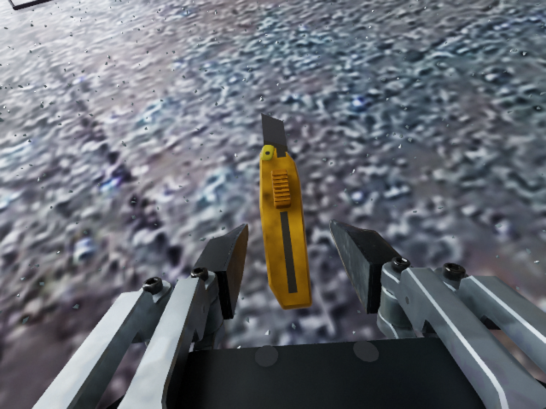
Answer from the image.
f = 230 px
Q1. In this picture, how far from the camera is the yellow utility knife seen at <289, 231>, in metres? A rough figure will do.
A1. Depth: 0.13 m.

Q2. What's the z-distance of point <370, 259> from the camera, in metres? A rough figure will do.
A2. Roughly 0.08 m.

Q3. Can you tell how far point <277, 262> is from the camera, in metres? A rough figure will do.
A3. Approximately 0.12 m.

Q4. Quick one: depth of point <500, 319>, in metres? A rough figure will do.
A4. About 0.05 m from the camera.

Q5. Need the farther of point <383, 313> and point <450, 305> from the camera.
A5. I think point <383, 313>.

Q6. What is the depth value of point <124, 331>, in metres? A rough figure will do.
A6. About 0.05 m from the camera.

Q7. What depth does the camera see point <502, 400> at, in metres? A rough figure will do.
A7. About 0.03 m from the camera.

